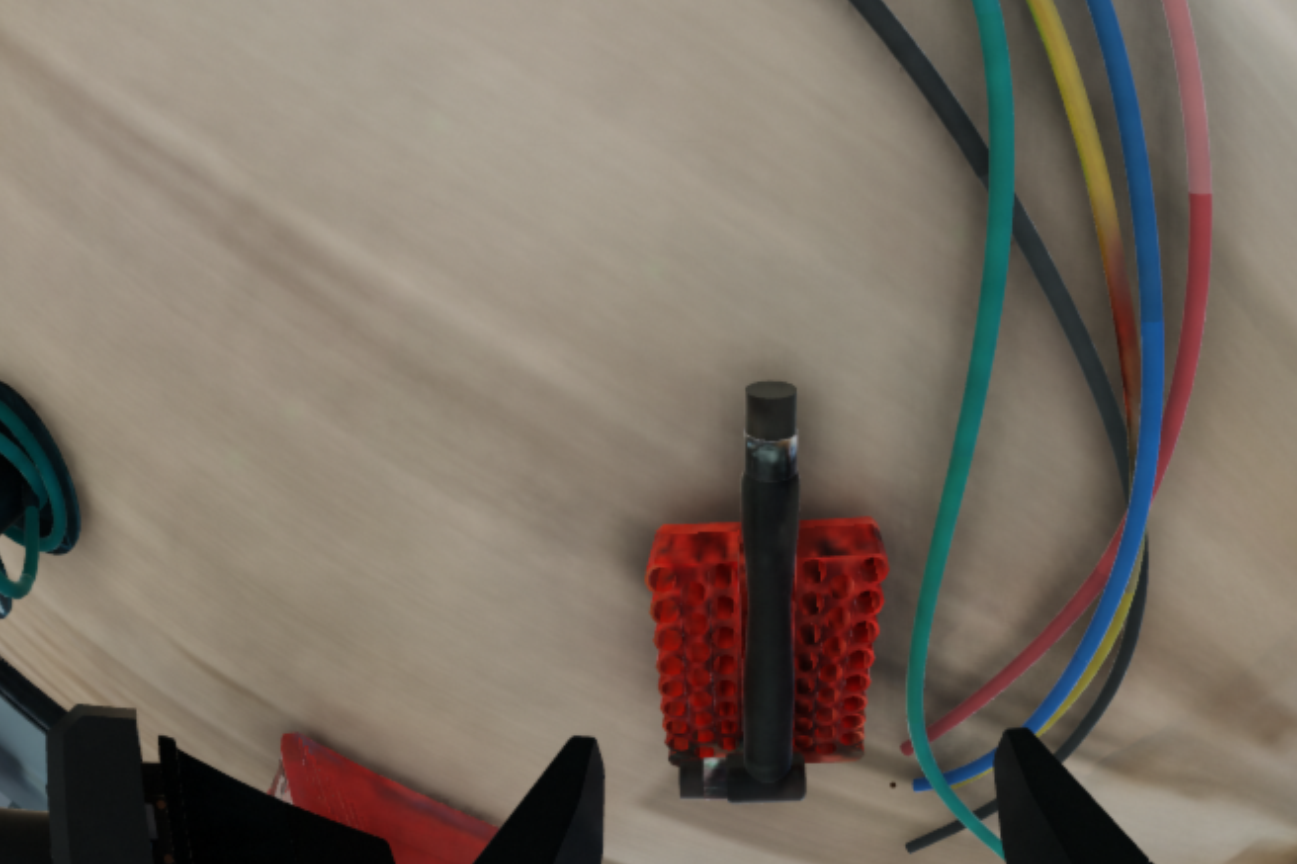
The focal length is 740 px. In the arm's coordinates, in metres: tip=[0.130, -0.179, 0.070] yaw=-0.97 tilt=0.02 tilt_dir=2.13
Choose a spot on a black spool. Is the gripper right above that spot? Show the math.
Black spool: at (70, 540)
Going straight down, the gripper lands at: (796, 607)
Gap right in the picture ≈ -0.231 m
Gap up in the picture ≈ -0.008 m (as if seen from straight overhead; perspective puts the point's pixel above the landing spot)
Picture right, in the arm's axes = (cos(yaw), sin(yaw)) = (cos(-0.97), sin(-0.97)) = (0.565, -0.825)
Picture up, in the arm's axes = (-sin(yaw), cos(yaw)) = (0.825, 0.565)
Move = gap right × picture right + gap up × picture up = -0.231 × (0.565, -0.825) + (-0.008) × (0.825, 0.565) = (-0.137, 0.186) m
Target = tip + move = (0.130, -0.179) + (-0.137, 0.186) = (-0.007, 0.007) m
Distance to move = √((-0.137)² + 0.186²) = 0.231 m
Lined up (within 0.02 m)? 0.231 ≥ 0.02, so no
